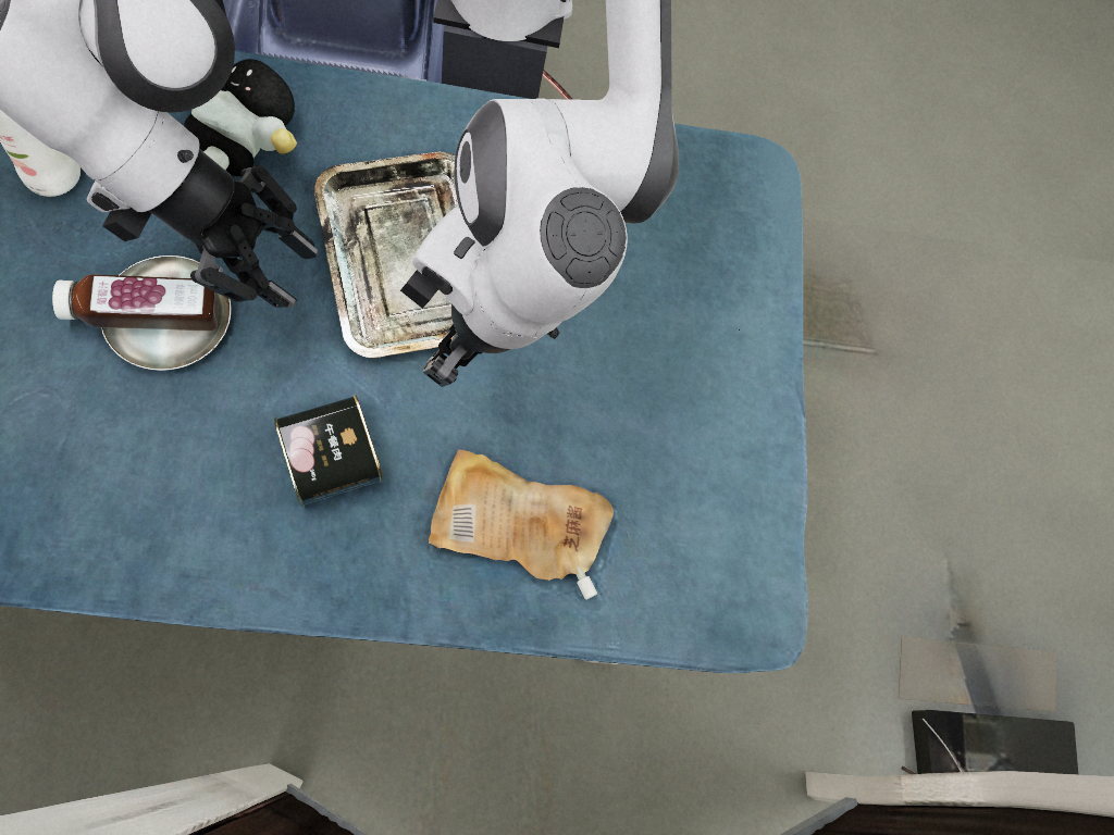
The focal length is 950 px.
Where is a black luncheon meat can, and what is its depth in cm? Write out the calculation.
Position in the image: (327, 447)
Edges: (315, 407), (341, 492)
Apparent size = √((341 − 315)² + (492 − 407)²) = 89 px
Actual size ≈ 9.5 cm
Depth = focal length × actual size / apparent size = 950 × 9.5 / 89 = 101.4 cm
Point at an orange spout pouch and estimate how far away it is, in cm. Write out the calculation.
Position in the image: (532, 510)
Edges: (440, 494), (599, 547)
Apparent size = √((599 − 440)² + (547 − 494)²) = 168 px
Actual size ≈ 18.5 cm
Depth = focal length × actual size / apparent size = 950 × 18.5 / 168 = 104.6 cm
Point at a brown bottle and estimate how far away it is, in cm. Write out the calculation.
Position in the image: (136, 297)
Edges: (142, 329), (145, 276)
Apparent size = √((145 − 142)² + (329 − 276)²) = 53 px
Actual size ≈ 5.9 cm
Depth = focal length × actual size / apparent size = 950 × 5.9 / 53 = 105.8 cm
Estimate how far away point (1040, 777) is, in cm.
102.6
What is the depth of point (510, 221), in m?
0.709
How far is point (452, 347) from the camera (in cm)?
88.6
